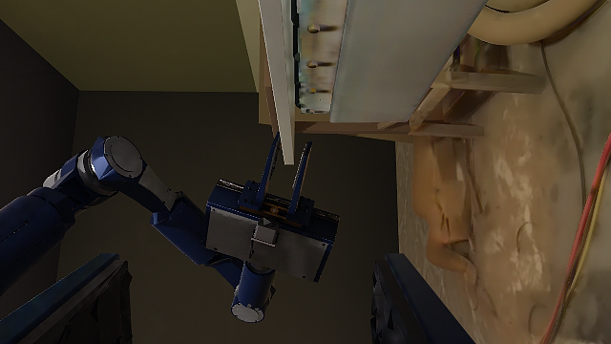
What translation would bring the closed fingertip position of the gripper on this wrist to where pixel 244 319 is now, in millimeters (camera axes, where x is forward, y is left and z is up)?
(639, 79, -188)

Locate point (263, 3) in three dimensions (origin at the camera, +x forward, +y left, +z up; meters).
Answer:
(0.207, 0.017, 0.070)

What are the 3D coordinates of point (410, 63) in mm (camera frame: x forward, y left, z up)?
(319, -67, 69)

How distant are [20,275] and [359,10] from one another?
0.43m

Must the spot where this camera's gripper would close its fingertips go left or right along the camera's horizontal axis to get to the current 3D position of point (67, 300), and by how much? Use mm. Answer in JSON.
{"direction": "left", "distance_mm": 25}

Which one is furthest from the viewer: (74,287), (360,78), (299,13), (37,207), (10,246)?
(37,207)

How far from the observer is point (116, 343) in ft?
0.28

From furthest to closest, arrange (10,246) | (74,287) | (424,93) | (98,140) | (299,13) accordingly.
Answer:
1. (98,140)
2. (10,246)
3. (424,93)
4. (299,13)
5. (74,287)

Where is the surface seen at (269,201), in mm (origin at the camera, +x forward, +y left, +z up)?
(595, 43, -35)

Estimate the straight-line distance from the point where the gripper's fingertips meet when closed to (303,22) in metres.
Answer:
0.22

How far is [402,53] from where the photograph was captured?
0.30m

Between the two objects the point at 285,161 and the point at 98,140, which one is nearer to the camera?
the point at 285,161

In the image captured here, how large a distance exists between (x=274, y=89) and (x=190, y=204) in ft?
1.32

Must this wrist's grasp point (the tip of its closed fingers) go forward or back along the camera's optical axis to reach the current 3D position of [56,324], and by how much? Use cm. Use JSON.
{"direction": "back", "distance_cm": 2.9}

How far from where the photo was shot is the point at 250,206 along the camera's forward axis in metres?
0.57

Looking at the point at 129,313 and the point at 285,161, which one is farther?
the point at 285,161

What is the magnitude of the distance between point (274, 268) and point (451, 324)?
573 millimetres

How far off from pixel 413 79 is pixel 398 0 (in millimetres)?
106

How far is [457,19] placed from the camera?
0.26m

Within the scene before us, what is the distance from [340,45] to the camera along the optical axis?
0.32 meters

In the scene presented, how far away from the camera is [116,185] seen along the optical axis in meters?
0.62

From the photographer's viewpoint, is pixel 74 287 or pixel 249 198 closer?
pixel 74 287

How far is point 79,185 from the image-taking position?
0.61 metres

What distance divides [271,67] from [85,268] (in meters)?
0.20

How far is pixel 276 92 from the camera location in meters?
0.30

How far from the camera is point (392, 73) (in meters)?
0.33
